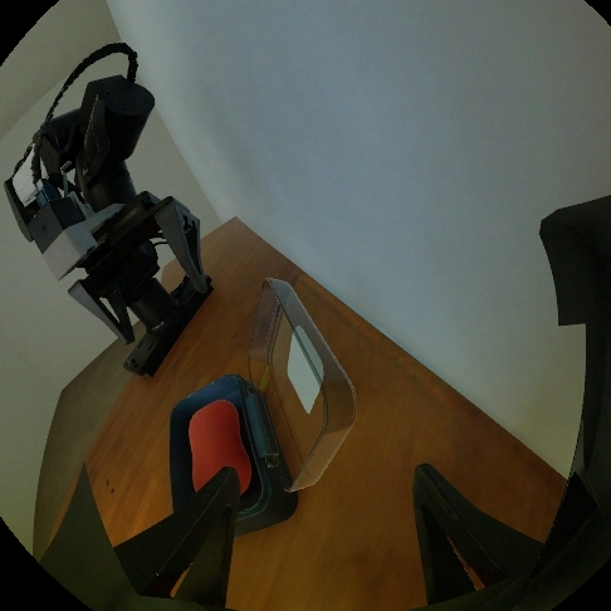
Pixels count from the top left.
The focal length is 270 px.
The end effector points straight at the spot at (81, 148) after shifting 0.256 m to the left and 0.189 m up.
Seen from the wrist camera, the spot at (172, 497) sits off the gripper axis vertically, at 0.081 m down.
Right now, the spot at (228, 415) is 0.120 m from the gripper tips.
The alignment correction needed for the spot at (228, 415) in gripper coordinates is 0.073 m to the left and 0.047 m down.
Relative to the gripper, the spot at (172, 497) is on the left.
